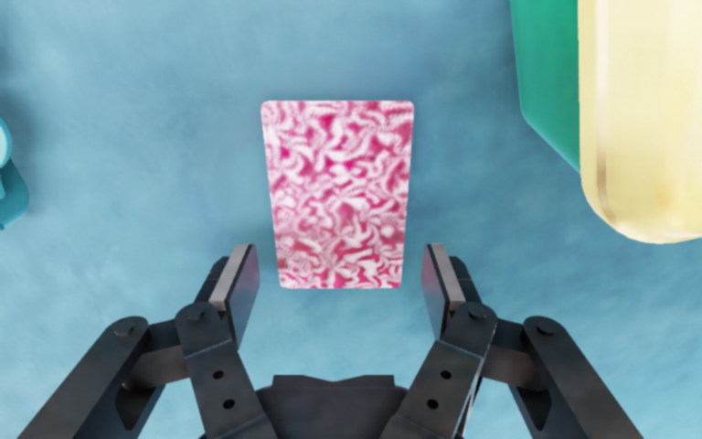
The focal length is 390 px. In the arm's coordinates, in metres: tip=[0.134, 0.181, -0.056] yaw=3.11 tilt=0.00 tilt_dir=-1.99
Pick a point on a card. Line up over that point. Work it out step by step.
Card: at (363, 165)
Spot straight below the gripper: (340, 248)
Gap right in the picture: about 0.009 m
Gap up in the picture: about 0.039 m
Picture right, in the arm's axes = (cos(yaw), sin(yaw)) = (cos(3.11), sin(3.11)) = (-1.000, 0.032)
Picture up, in the arm's axes = (-sin(yaw), cos(yaw)) = (-0.032, -1.000)
Move = gap right * picture right + gap up * picture up = 0.009 * (-1.000, 0.032) + 0.039 * (-0.032, -1.000) = (-0.010, -0.039) m
Target = tip + move = (0.134, 0.181) + (-0.010, -0.039) = (0.124, 0.142) m
Length of the move = sqrt((-0.010)^2 + (-0.039)^2) = 0.040 m
Lined up already (within 0.02 m)? 0.040 >= 0.02, so no
